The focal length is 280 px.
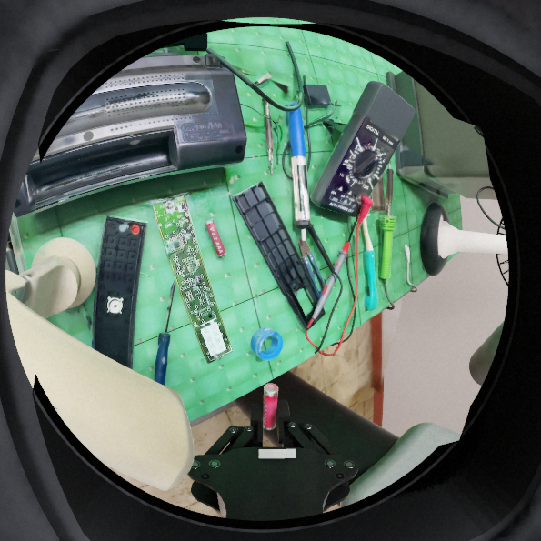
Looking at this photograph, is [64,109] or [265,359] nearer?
[64,109]

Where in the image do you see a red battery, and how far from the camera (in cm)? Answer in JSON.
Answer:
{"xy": [268, 390], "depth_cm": 17.0}

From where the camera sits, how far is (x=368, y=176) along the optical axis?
0.346m

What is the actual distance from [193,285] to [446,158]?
45.0 centimetres

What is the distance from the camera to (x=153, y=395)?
0.067 m

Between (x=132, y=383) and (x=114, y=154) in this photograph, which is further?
(x=114, y=154)

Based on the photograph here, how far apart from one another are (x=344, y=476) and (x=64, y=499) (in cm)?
14.1

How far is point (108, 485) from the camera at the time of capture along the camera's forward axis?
0.010 metres

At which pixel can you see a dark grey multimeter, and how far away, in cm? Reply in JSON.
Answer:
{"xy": [345, 190], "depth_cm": 34.7}

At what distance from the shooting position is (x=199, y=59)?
8.26 inches

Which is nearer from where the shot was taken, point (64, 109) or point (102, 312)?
point (64, 109)

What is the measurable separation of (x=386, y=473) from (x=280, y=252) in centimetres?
29.4

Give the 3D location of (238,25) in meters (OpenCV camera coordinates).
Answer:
(-0.002, -0.014, 0.011)

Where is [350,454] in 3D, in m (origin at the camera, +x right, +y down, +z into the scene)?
(0.102, 0.230, 0.285)

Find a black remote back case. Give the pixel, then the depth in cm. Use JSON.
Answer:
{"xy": [275, 234], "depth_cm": 34.4}

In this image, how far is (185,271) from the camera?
288mm

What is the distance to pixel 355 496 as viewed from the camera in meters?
0.214

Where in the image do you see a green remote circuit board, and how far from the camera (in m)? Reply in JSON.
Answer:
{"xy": [189, 284], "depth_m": 0.291}

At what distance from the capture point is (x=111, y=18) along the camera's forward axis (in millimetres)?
11

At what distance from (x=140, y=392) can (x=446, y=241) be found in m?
0.655

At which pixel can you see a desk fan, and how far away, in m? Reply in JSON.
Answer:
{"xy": [434, 245], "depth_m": 0.551}

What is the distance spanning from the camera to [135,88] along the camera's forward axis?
0.582 feet
